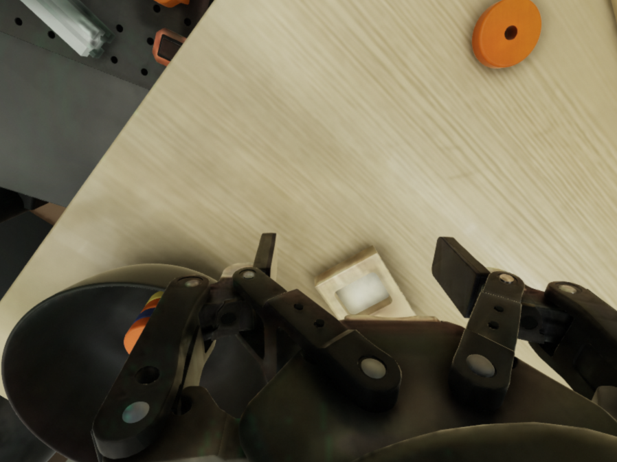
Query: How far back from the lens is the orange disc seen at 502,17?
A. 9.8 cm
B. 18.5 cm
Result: B
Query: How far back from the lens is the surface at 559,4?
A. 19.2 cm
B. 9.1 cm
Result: A
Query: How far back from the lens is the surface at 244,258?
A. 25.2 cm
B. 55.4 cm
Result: A
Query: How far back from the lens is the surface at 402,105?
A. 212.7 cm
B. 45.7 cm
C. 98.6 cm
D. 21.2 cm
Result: D
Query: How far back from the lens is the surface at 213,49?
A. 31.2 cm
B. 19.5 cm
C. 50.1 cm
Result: B
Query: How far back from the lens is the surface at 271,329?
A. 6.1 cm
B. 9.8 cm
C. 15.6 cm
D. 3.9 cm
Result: B
